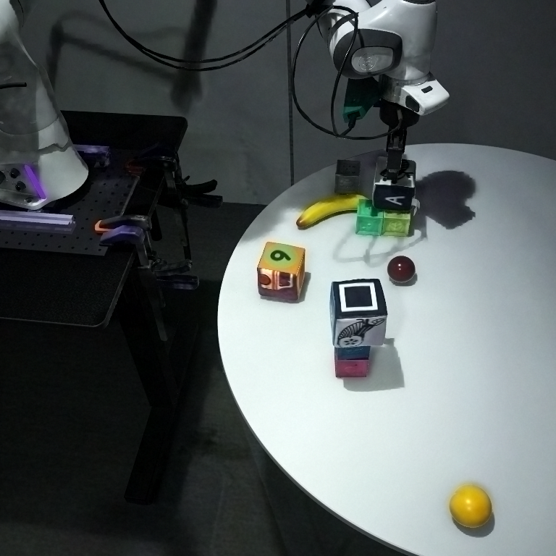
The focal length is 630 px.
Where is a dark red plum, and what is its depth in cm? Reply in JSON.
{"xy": [405, 271], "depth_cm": 121.2}
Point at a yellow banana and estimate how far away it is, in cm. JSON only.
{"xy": [308, 216], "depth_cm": 134.3}
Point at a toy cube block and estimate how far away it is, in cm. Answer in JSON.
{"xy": [276, 261], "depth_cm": 118.5}
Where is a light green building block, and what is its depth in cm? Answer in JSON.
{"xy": [397, 226], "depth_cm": 131.1}
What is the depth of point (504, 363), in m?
1.114
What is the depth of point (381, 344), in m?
1.009
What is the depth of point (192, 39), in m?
2.002
